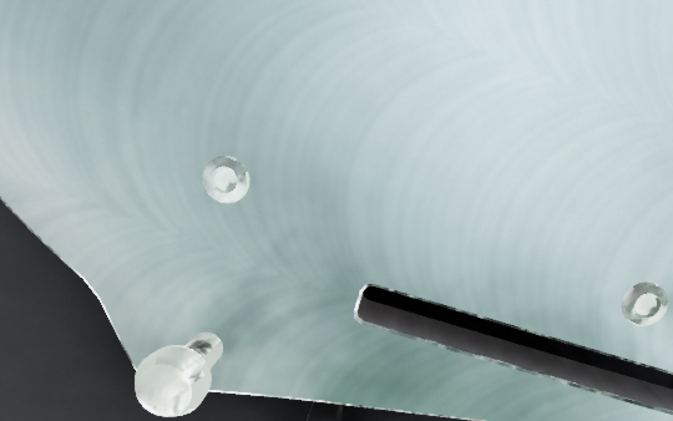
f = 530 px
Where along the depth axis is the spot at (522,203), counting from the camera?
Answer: Roughly 11.9 centimetres.
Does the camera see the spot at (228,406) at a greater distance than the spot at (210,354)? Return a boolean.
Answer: True
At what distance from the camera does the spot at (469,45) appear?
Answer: Roughly 11.8 centimetres.
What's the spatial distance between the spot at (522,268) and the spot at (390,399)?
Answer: Roughly 4.6 centimetres.
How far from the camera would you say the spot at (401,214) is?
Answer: Roughly 12.3 centimetres.
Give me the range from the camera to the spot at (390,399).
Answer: Roughly 12.7 centimetres.
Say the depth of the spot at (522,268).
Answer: Roughly 12.0 centimetres.
